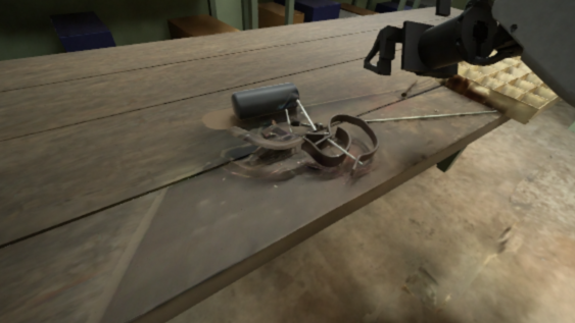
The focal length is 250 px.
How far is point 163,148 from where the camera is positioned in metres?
0.393

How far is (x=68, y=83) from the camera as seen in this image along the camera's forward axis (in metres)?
0.514

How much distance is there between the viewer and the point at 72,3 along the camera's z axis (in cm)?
96.8

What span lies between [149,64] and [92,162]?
13.39 inches

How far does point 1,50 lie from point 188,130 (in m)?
1.113

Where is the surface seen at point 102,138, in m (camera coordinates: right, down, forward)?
(-0.302, -0.040, 0.401)

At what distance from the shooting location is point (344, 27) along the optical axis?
3.019ft

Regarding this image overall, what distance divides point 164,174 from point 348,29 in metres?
0.858

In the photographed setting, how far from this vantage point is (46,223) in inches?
11.48

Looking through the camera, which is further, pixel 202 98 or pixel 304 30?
pixel 304 30

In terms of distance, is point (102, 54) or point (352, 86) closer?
point (352, 86)

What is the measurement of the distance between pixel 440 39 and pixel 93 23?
3.539 feet

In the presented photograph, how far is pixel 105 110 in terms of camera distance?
45.4cm

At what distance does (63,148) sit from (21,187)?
7.8 cm

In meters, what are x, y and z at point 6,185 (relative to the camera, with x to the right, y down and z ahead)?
(-0.369, 0.031, 0.325)

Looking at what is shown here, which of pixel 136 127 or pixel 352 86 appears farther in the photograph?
pixel 352 86

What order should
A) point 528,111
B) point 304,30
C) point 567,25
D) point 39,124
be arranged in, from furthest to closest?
1. point 304,30
2. point 528,111
3. point 39,124
4. point 567,25

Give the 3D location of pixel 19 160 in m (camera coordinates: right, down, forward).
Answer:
(-0.387, -0.003, 0.357)

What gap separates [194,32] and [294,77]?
0.734 m

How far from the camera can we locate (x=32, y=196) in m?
0.316

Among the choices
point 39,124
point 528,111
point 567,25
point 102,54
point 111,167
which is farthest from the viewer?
point 102,54

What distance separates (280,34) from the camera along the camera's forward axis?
81.7 cm

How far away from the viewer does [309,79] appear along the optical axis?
592mm
